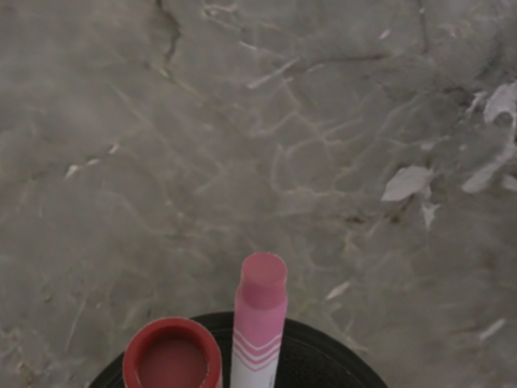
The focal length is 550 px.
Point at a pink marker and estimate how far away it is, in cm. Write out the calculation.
Pixel: (259, 364)
Opposite edges: (233, 319), (284, 322)
Apparent size = √((284 − 233)² + (322 − 319)²) = 51 px
True size ≈ 1.1 cm
Depth = focal length × true size / apparent size = 550 × 1.1 / 51 = 11.9 cm
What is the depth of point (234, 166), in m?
0.251
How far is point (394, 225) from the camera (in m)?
0.244
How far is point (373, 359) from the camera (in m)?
0.225
